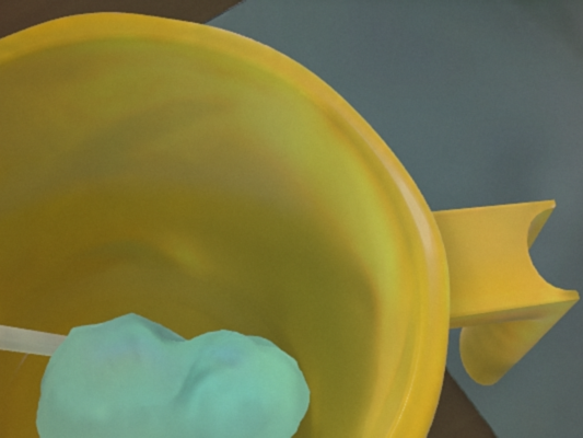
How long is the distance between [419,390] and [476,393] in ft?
0.42

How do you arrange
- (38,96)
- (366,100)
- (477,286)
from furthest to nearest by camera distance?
(366,100) > (38,96) > (477,286)

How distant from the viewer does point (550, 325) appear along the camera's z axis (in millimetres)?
291

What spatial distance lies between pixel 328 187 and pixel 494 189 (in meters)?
0.12

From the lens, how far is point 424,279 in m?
0.26

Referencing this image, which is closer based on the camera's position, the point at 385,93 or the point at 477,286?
the point at 477,286

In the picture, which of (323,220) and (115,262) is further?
(115,262)

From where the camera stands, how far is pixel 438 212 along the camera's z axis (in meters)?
0.28

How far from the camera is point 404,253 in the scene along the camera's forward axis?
27.1 cm

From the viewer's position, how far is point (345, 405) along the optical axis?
0.32 meters

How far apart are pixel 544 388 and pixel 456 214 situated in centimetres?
12.1

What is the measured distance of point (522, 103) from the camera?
0.41 m

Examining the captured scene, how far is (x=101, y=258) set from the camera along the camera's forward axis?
0.37 metres

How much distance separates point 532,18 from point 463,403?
0.13 meters

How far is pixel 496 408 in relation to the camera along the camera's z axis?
377 millimetres

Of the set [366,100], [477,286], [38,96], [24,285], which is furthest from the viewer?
[366,100]

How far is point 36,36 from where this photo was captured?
0.910ft

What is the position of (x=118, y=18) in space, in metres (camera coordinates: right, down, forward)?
(-0.036, -0.042, 0.282)

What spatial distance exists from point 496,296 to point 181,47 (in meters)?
0.08

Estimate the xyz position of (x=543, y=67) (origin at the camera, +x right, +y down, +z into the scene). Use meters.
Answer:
(0.079, -0.048, 0.420)

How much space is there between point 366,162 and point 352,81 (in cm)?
14.0

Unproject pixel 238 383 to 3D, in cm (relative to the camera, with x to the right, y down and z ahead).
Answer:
(-1.1, 3.4, 27.8)

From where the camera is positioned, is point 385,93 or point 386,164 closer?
point 386,164
